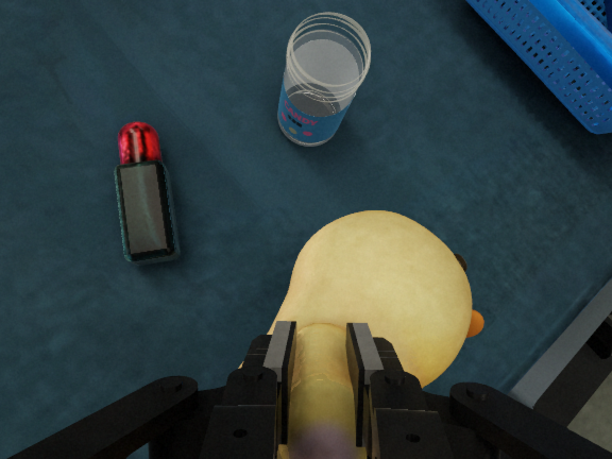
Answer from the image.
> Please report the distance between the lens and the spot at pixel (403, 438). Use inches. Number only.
3.1
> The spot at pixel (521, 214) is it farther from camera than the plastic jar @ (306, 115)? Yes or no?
yes
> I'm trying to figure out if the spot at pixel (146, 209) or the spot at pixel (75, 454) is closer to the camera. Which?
spot at pixel (75, 454)
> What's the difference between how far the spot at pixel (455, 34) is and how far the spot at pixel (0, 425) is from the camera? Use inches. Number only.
4.3
